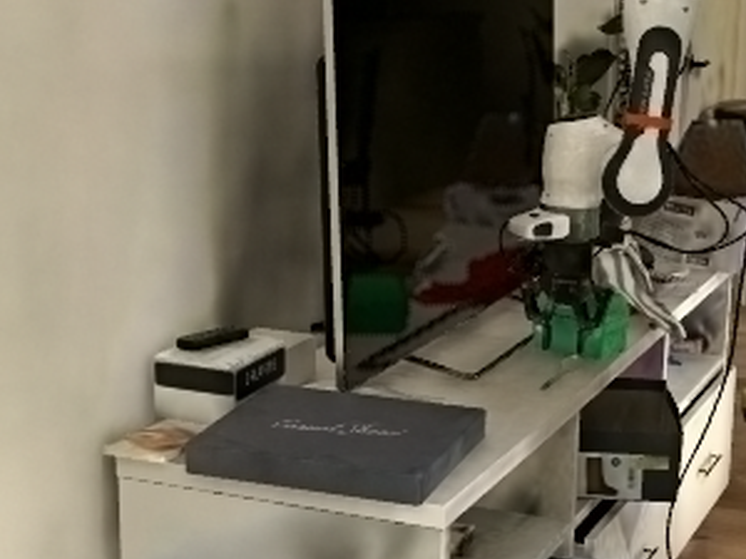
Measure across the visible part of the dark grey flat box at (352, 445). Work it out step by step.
Physical span ≈ 32.7 cm
Endpoints: (206, 428), (464, 458)
Apparent span = √((464 − 206)² + (458 − 428)²) = 260 px
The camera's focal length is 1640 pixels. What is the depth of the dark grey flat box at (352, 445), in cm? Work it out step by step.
Depth = focal length × physical span / apparent span = 1640 × 32.7 / 260 = 206.3 cm
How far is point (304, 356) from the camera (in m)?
2.41
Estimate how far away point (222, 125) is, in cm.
233.0
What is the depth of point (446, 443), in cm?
203.0
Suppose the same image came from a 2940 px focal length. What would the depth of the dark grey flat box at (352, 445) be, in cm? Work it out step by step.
Depth = focal length × physical span / apparent span = 2940 × 32.7 / 260 = 369.8 cm
